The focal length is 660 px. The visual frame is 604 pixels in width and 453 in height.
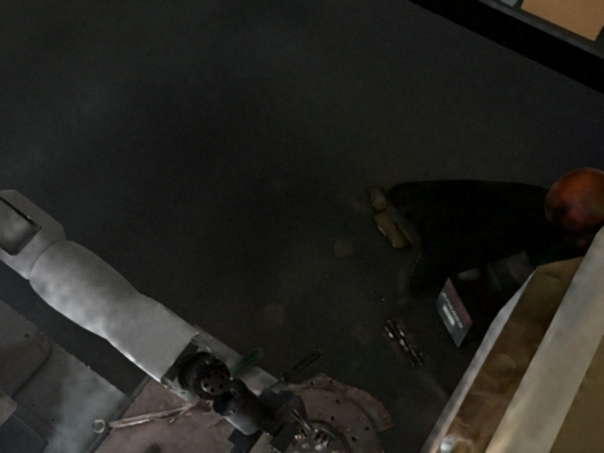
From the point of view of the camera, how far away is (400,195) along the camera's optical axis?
7.219 feet

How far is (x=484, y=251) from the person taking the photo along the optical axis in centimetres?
206.8

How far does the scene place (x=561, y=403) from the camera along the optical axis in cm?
88.1

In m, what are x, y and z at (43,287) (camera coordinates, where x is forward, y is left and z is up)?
(1.034, 0.401, -0.095)

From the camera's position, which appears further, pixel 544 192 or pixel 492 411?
pixel 544 192

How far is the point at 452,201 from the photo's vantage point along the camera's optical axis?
2157 mm

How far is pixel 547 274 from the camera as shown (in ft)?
4.753

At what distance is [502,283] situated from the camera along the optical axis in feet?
6.135

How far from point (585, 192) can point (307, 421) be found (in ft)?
4.175

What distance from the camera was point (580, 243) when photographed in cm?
206.3

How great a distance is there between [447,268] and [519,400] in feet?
2.916

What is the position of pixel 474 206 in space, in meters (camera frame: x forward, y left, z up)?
(2.136, -0.553, 0.065)

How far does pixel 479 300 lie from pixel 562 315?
764 millimetres

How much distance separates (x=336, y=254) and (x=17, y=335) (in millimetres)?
965

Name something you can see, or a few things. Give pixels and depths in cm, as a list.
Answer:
- dark sack (513, 224): 209.1 cm
- combination wrench (139, 418): 147.8 cm
- green handled screwdriver (248, 362): 153.9 cm
- clutch pressure plate (375, 408): 143.4 cm

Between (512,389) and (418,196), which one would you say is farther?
(418,196)

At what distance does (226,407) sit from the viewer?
1012 mm

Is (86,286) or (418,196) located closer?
(86,286)
